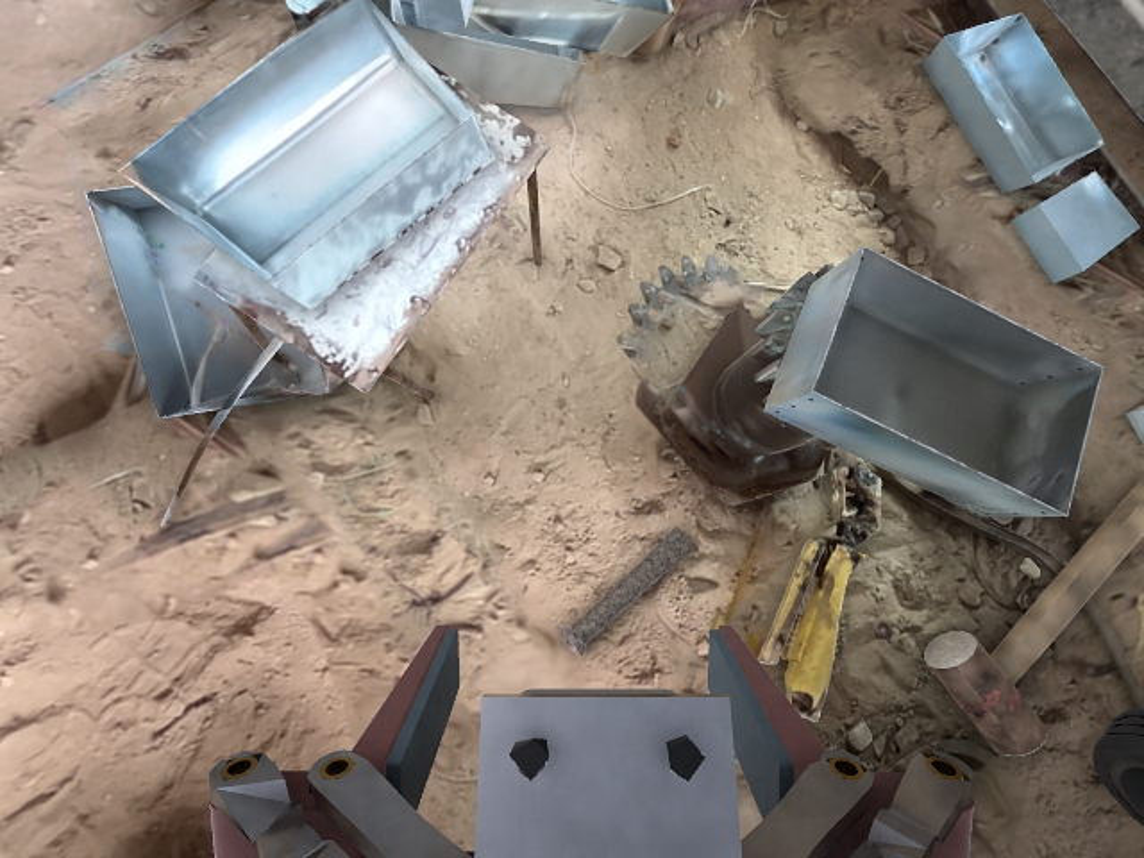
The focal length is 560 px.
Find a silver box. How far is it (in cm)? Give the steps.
Position in the image: (301, 151)
Edges: (212, 242), (428, 63)
Apparent size = √((428 − 212)² + (242 − 63)²) = 281 px
True size ≈ 16.6 cm
Depth = focal length × true size ÷ apparent size = 560 × 16.6 ÷ 281 = 33.1 cm
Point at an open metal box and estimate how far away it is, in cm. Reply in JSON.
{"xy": [905, 336], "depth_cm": 34.6}
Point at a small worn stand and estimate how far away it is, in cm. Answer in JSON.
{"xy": [397, 295], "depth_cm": 34.2}
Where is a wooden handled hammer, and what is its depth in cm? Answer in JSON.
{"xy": [966, 669], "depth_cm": 45.0}
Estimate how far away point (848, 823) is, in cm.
9.5
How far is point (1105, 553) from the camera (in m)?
0.50
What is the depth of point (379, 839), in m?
0.09
